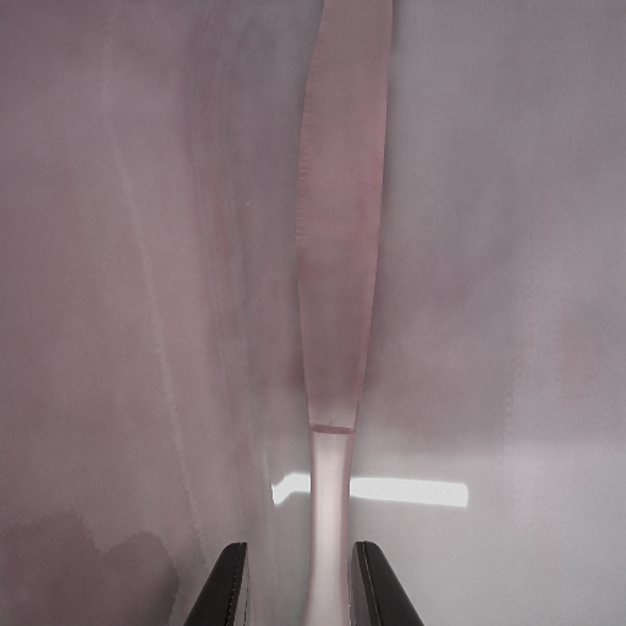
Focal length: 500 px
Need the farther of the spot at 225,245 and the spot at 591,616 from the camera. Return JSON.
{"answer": "spot at 591,616"}
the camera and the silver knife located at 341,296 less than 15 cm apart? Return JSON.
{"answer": true}
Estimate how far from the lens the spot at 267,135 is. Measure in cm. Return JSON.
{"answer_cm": 9.6}
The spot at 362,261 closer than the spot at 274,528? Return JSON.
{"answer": true}
